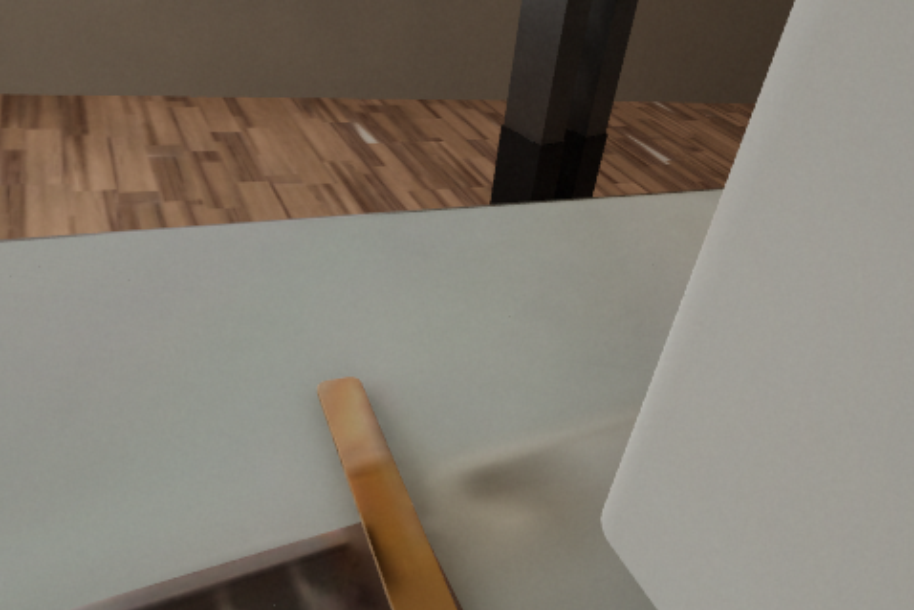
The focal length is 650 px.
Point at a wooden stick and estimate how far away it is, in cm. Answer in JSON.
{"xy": [375, 486], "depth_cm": 14.7}
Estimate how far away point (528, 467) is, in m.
0.164
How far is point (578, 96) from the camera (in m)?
0.922
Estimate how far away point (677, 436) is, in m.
0.121
